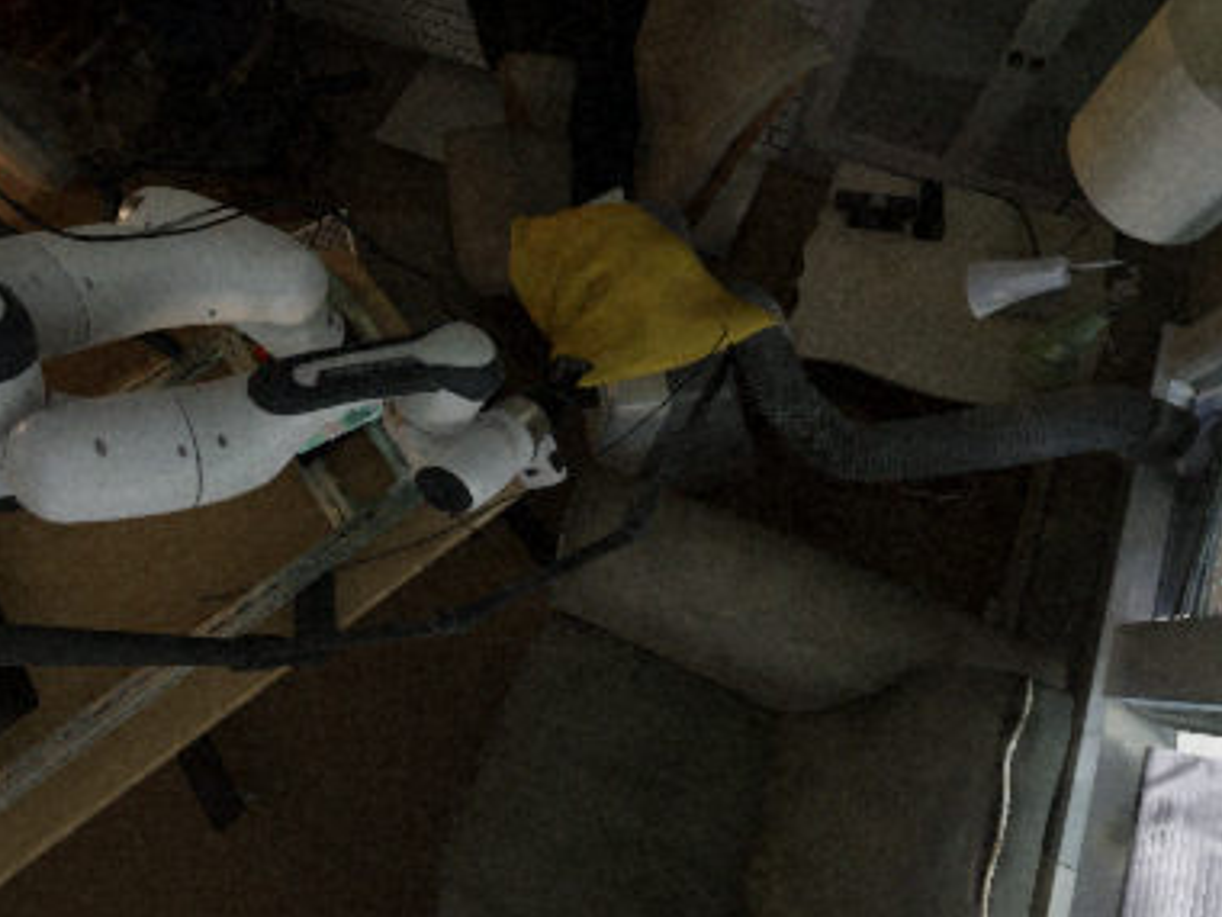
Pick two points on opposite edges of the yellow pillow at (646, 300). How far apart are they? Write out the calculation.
Actual size ≈ 28.9 cm
Endpoints: (624, 202), (662, 369)
Size in the image = √((662 - 624)² + (369 - 202)²) = 171 px
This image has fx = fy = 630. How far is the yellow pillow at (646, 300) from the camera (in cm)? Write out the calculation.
Distance from the camera = focal length · actual size / size in the image = 630 · 28.9 / 171 = 106.5 cm
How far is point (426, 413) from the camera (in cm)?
69.9
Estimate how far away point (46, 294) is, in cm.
55.3
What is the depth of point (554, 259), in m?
1.02
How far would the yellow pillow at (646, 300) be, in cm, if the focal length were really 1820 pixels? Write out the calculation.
Distance from the camera = focal length · actual size / size in the image = 1820 · 28.9 / 171 = 307.6 cm
